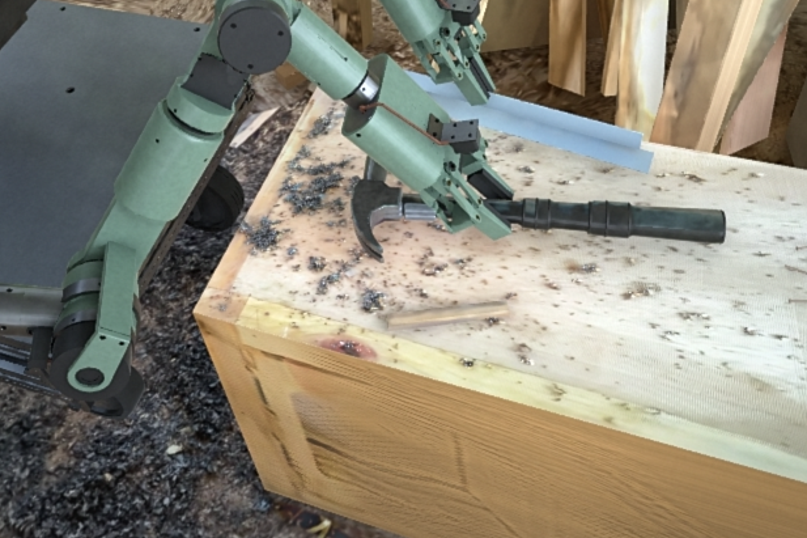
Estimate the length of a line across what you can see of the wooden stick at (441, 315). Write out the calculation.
Actual size ≈ 11.6 cm
Endpoints: (387, 322), (508, 308)
Apparent size = √((508 - 387)² + (322 - 308)²) = 122 px
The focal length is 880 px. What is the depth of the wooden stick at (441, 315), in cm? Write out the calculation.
Depth = focal length × actual size / apparent size = 880 × 11.6 / 122 = 83.7 cm
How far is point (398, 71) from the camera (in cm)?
81.6
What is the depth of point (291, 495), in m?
1.158
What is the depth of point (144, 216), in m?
0.771
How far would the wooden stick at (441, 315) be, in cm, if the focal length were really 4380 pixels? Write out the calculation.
Depth = focal length × actual size / apparent size = 4380 × 11.6 / 122 = 416.5 cm
